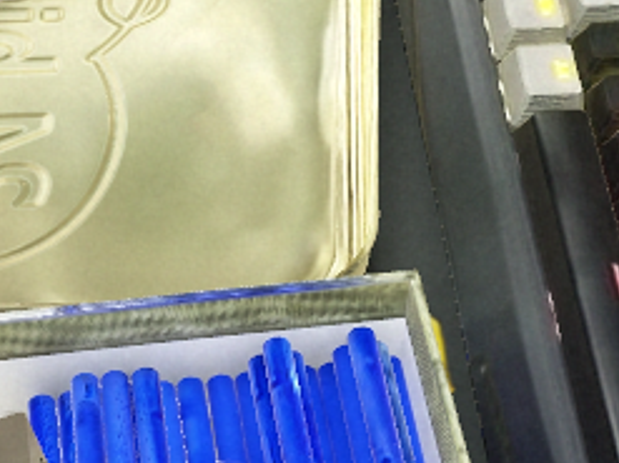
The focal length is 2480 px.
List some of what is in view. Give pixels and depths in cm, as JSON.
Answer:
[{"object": "blue cylinder", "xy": [246, 419], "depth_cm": 56.0}]

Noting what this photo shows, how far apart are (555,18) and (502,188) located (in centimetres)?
5.2

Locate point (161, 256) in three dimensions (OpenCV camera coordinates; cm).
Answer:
(-3.6, 0.6, 60.2)

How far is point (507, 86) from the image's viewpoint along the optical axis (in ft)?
2.02

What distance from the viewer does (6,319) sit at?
54.8 cm

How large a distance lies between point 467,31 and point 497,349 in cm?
10.0

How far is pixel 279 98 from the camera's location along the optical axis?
0.64 metres

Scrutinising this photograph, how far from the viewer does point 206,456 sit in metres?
0.55

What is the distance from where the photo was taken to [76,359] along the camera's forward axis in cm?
56.1

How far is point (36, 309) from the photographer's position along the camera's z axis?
550 millimetres

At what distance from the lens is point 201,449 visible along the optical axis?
0.55 meters

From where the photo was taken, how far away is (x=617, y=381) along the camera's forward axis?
0.54 meters

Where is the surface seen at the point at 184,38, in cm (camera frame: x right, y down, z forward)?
(-3.3, -5.1, 65.4)

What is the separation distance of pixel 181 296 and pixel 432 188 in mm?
95

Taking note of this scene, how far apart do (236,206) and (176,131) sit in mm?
30
